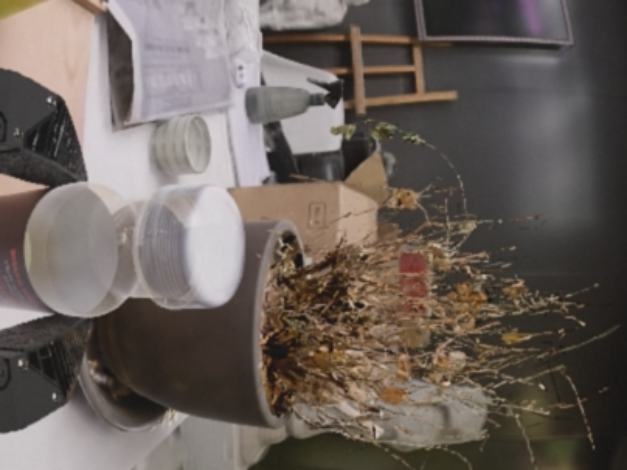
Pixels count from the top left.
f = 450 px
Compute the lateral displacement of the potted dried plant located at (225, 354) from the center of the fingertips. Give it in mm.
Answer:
41 mm right
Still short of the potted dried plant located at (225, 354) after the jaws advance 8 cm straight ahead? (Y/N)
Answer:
Y
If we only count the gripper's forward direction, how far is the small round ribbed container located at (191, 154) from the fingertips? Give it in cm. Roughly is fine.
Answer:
~40 cm
